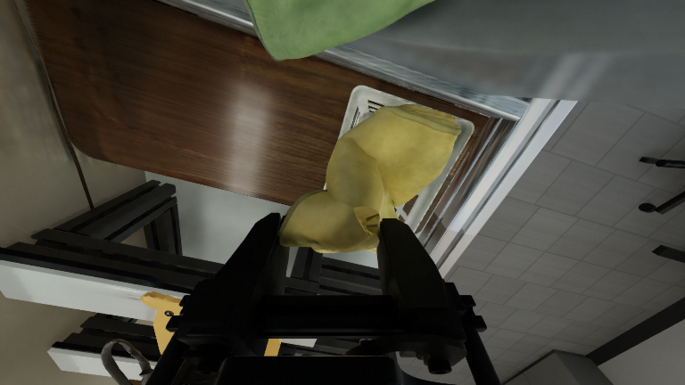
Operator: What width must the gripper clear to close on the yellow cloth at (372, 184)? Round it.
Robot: Maybe 7cm.
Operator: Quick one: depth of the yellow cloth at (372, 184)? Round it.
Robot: Looks like 8cm.
